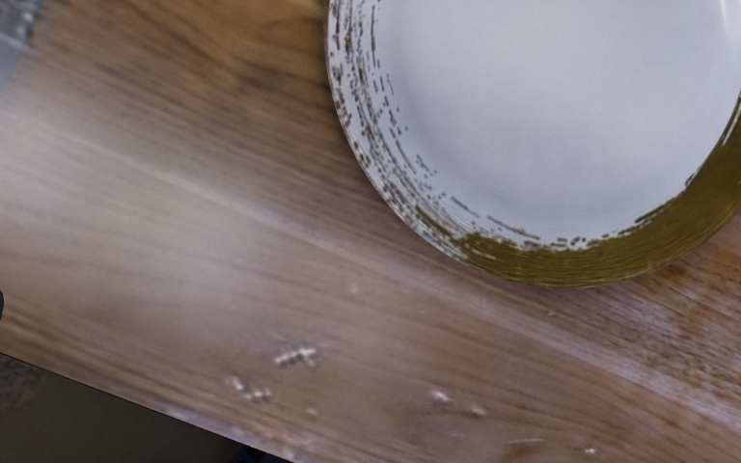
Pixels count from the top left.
Input: Which way should you move, and how far in each direction, so you point directly at the spot at pixel (348, 311) in cm? A rough figure will do.
Output: Left by 2 centimeters and down by 16 centimeters
Input: What is the distance that the fingertips are from the spot at pixel (654, 312) in cm? A rough figure will do.
Output: 41 centimeters
Input: lateral offset of the spot at pixel (556, 421) from the end effector's fingertips. I need it in cm. A rough figure will do.
Output: Right by 9 centimeters
Input: How far forward along the tool axis does the spot at pixel (556, 421) sit relative to the gripper's fingertips in cm? A rough figure will do.
Output: 32 centimeters
Input: How far should the end effector advance along its axis to be level with the spot at pixel (348, 311) in cm? A rough figure will do.
Output: 31 centimeters
